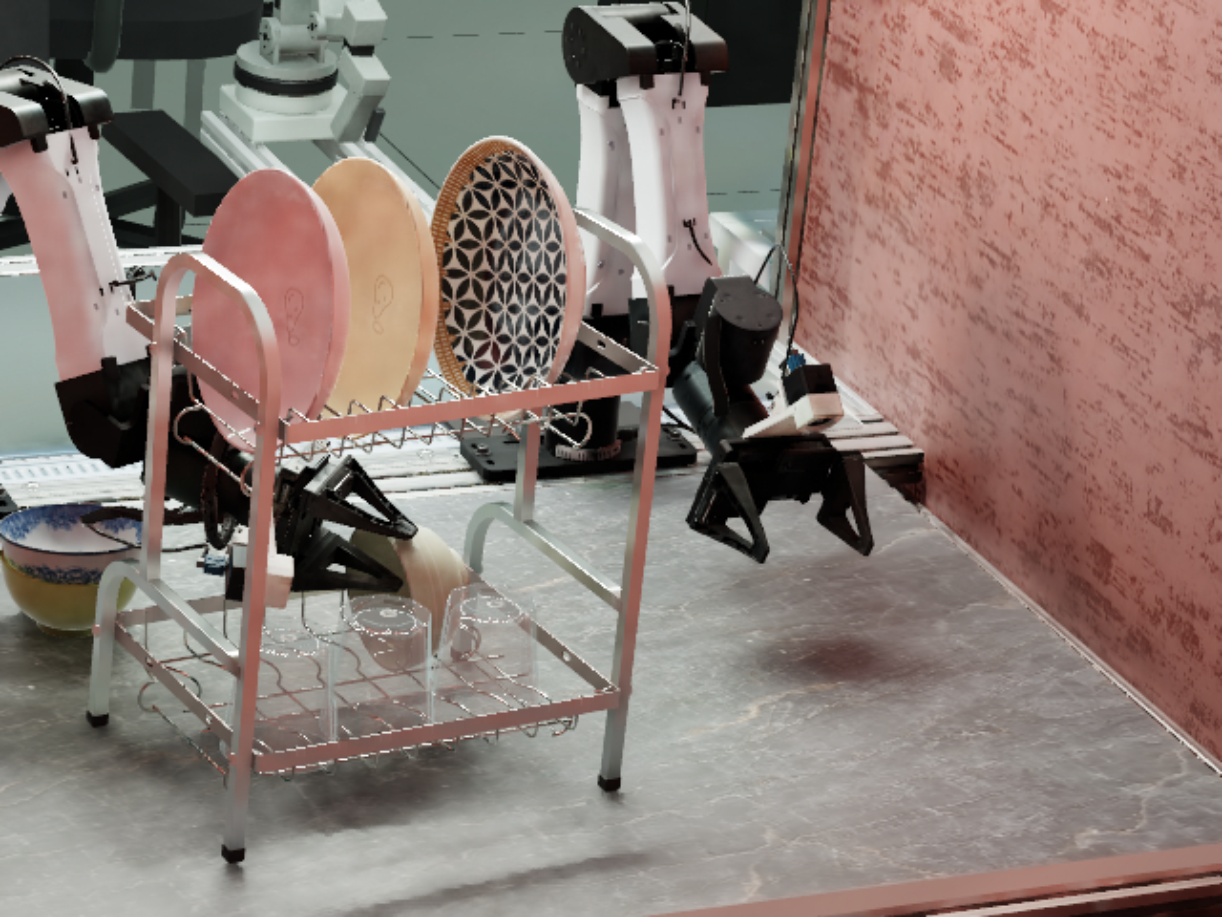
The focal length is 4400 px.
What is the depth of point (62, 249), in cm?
327.8
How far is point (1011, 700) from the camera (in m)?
3.427
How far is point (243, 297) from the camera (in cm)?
293.4
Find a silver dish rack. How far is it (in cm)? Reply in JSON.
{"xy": [606, 386], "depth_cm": 306.1}
